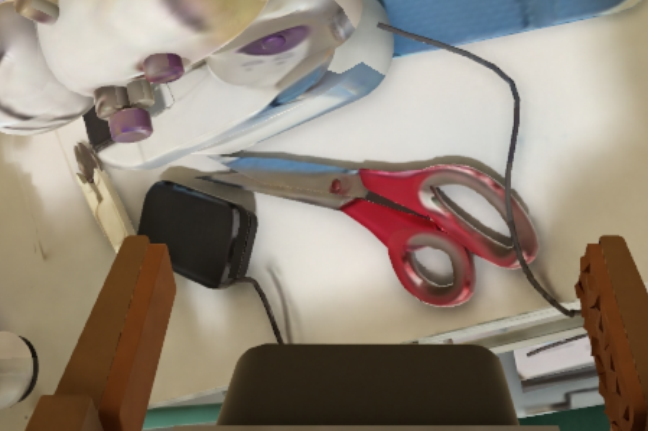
Which one is less far from the gripper tips: the dark grey cord or the black foot pedal at pixel x=217, y=225? Answer in a sentence.

It's the dark grey cord.

Are the gripper fingertips closer than 800 millimeters to the white mini sewing machine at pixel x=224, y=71? (yes/no)

Yes.

how far left-right is the spot at x=328, y=54 relative to the hand
Tell me briefly.

About 29 millimeters left.

Is the red handled scissors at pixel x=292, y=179 sitting left or right of the fingertips? Tell me briefly.

Left.

Should you shift left or right to be lined up with the spot at x=345, y=32? Answer in a sentence.

I'm going with left.

how far forward along the gripper's axis is the red handled scissors relative to the finger tips
Tell me briefly.

About 325 millimeters along the axis.

